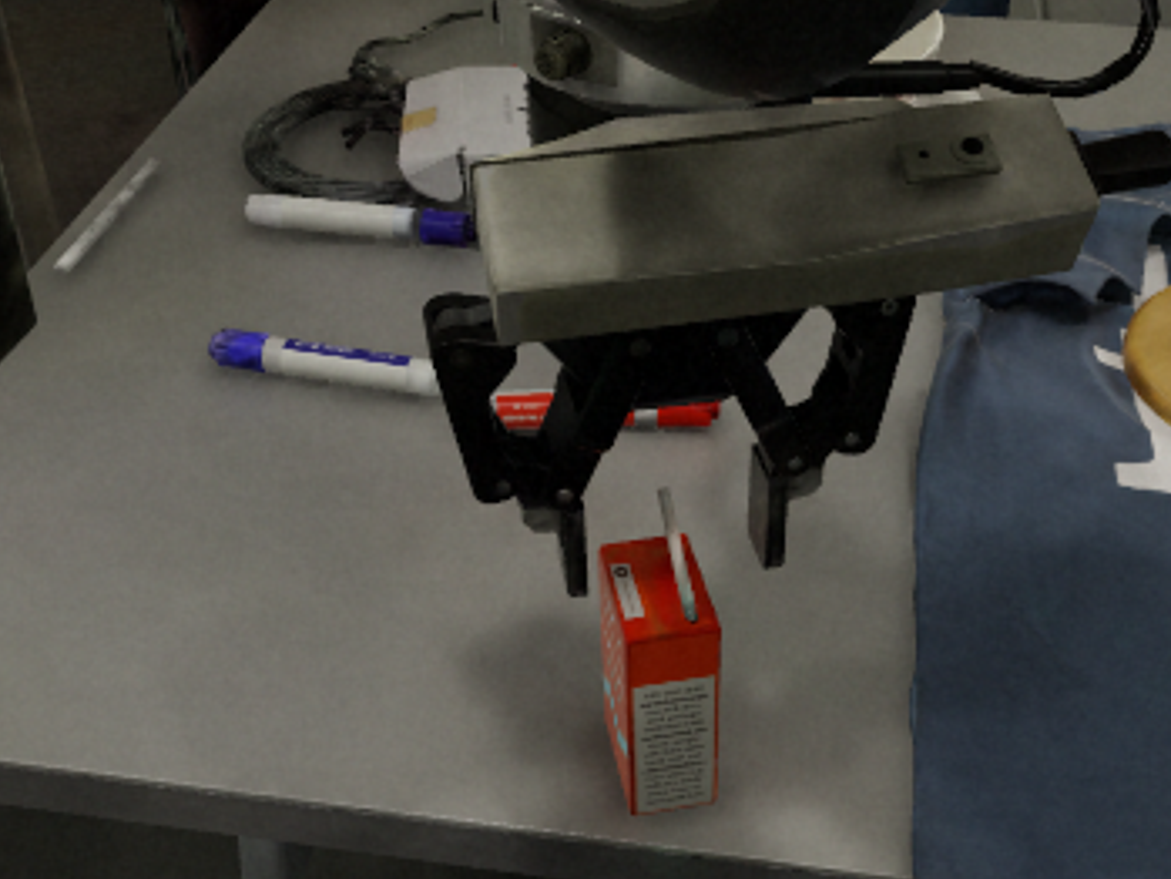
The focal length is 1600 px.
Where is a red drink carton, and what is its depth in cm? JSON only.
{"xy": [645, 629], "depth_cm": 51.4}
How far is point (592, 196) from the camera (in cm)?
34.6
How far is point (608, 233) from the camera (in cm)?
34.0
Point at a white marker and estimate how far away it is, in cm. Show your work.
Location: (273, 209)
Edges: (245, 208), (418, 224)
Span in the image = sqrt((418 - 245)^2 + (224 - 208)^2) = 174 px
True span: about 9.9 cm
Distance = focal length * true span / span in the image = 1600 * 9.9 / 174 = 91.0 cm
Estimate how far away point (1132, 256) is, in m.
0.826
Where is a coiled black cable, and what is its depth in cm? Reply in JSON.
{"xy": [256, 135], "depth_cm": 95.1}
